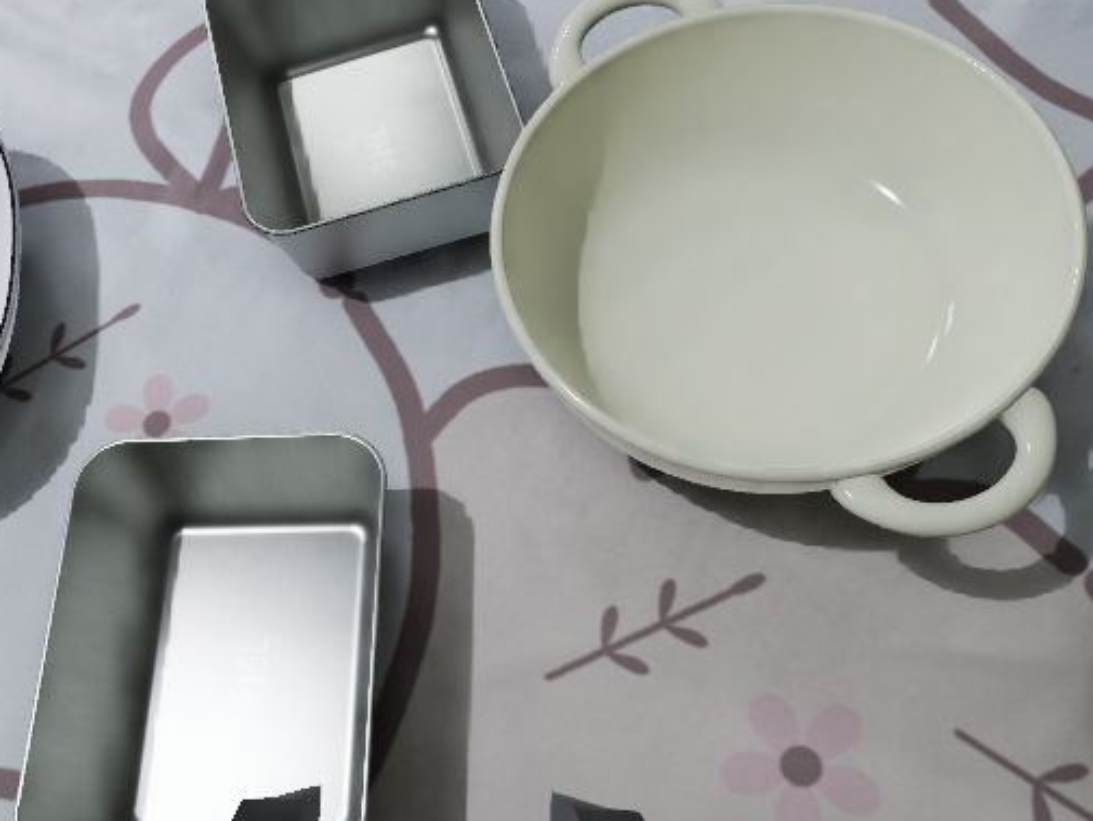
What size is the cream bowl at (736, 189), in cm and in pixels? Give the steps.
Actual size ≈ 17.7 cm
Edge pixels: (500, 179), (1075, 318)
Size in the image = √((1075 − 500)² + (318 − 179)²) = 592 px
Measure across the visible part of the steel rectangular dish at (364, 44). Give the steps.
Actual size ≈ 10.2 cm
Edge pixels: (229, 138), (501, 56)
Size in the image = √((501 − 229)² + (138 − 56)²) = 284 px
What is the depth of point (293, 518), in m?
0.358
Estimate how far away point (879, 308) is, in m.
0.352
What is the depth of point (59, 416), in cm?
39.1
